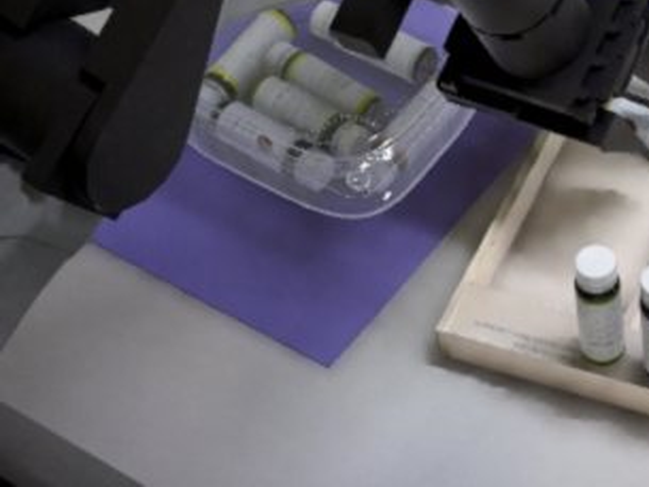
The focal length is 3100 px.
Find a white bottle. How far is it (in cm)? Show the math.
Position in the image: (609, 320)
Endpoints: (579, 322), (623, 318)
Apparent size = sqrt((623 - 579)**2 + (322 - 318)**2) = 44 px
True size ~ 2.3 cm
Depth = focal length * true size / apparent size = 3100 * 2.3 / 44 = 162.0 cm
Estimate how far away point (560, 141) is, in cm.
175.5
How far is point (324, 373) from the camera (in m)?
1.674
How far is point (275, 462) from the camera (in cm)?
163.9
